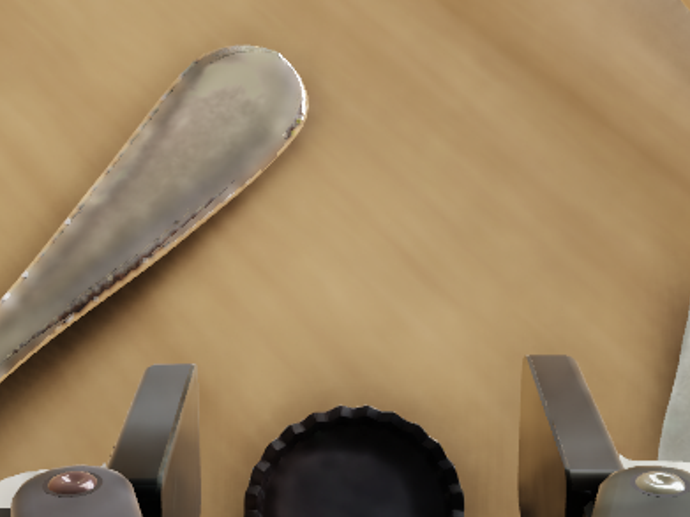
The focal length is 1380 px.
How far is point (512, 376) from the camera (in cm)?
21.7
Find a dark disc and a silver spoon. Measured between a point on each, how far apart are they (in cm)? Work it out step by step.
Dark disc: at (341, 514), depth ≈ 20.1 cm
Silver spoon: at (212, 145), depth ≈ 23.4 cm
Gap across the image ≈ 6.0 cm
Depth gap = 23.4 − 20.1 = 3.3 cm
Total distance = √(gap across the image² + depth gap²) = √(6.0² + 3.3²) = 6.8 cm
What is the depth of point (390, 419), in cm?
20.6
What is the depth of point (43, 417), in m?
0.214
